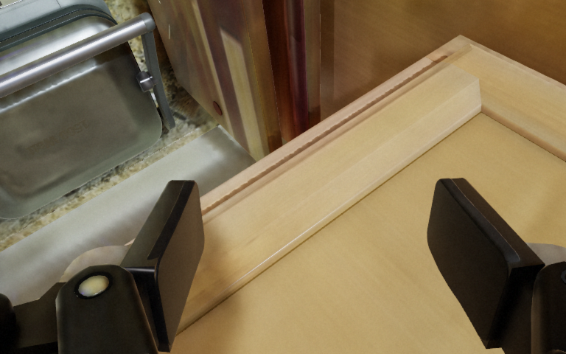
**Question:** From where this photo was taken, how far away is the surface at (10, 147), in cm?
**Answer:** 52.6

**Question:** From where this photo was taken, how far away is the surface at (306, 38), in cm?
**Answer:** 48.8

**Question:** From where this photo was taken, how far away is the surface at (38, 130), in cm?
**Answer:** 53.5

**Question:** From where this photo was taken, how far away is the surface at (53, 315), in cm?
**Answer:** 6.8

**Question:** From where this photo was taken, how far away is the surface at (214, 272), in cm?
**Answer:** 24.9

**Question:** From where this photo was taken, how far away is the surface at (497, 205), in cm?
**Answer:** 26.4

